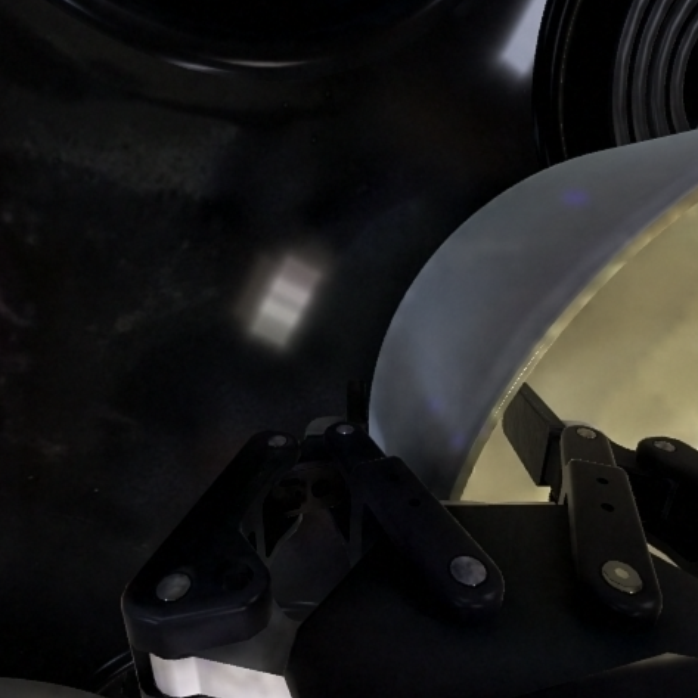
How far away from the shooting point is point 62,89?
0.154m

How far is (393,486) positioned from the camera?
93 mm

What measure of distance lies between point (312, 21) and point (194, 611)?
0.201 meters

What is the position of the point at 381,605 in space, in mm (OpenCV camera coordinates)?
(5, 43, 73)

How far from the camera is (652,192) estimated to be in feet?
0.310

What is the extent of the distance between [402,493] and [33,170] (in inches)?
6.64

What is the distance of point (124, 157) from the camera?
0.537 ft

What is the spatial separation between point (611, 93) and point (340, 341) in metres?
0.158

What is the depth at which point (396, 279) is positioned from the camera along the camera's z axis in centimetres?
20.0

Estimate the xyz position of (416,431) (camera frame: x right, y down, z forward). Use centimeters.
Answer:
(2.0, 2.4, 12.7)

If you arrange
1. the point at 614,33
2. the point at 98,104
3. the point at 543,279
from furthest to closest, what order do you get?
1. the point at 614,33
2. the point at 98,104
3. the point at 543,279

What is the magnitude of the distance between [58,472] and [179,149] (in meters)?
0.143

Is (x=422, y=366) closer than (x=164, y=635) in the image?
No

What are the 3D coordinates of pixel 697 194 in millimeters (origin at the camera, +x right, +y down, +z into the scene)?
(68, -30, 86)

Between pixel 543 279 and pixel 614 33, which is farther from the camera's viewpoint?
pixel 614 33

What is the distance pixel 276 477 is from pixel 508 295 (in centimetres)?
7.3

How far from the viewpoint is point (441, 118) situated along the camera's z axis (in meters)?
0.186

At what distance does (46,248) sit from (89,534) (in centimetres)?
12.6

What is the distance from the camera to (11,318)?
0.555ft

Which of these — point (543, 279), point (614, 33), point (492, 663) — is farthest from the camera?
point (614, 33)

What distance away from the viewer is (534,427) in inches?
5.55

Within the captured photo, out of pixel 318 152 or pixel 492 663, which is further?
pixel 318 152

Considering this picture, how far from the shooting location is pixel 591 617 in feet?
0.232
